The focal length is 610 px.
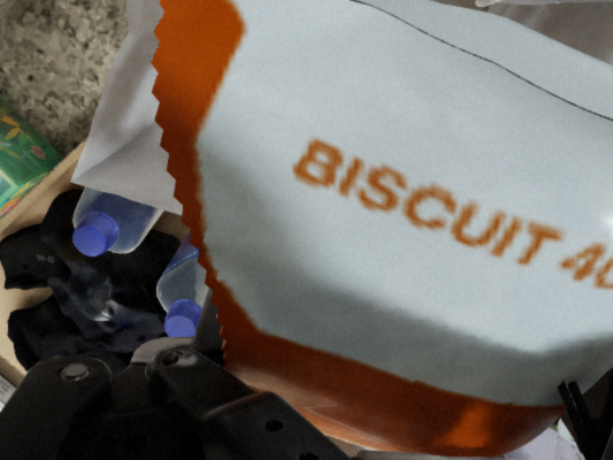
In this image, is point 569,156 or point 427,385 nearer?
point 569,156

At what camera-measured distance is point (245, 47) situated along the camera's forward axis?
96 millimetres

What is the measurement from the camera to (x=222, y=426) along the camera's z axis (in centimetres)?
9.1

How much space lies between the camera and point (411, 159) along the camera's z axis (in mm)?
92

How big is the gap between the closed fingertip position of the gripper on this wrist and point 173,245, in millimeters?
494

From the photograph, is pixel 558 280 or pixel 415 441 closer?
pixel 558 280

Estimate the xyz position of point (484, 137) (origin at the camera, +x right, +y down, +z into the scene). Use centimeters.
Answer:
(2.6, -1.3, 9.0)

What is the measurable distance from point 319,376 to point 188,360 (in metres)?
0.03

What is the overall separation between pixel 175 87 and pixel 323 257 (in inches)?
1.44

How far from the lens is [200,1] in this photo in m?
0.09

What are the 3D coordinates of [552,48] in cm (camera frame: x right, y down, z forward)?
(4.0, -3.0, 10.1)

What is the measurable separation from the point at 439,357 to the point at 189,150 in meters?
0.06

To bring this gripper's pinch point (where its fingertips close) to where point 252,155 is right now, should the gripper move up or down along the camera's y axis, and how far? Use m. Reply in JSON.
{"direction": "up", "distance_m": 0.034}

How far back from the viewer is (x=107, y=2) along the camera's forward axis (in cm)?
57.3

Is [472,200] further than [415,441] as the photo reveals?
No

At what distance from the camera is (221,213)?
10.5 cm

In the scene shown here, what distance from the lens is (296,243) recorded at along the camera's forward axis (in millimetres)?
104

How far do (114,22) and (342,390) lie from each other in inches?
21.53

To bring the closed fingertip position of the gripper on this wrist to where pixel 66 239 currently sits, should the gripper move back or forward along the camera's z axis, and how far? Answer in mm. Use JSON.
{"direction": "forward", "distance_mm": 452}

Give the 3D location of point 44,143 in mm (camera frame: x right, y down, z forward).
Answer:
(-267, -88, 622)

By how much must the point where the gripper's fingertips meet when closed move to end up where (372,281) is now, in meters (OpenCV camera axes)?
(-0.010, -0.014, -0.069)

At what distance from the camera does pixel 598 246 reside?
91mm

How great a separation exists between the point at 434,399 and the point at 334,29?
0.224ft

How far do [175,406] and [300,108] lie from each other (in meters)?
0.05

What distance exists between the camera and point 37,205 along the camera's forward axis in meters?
0.66
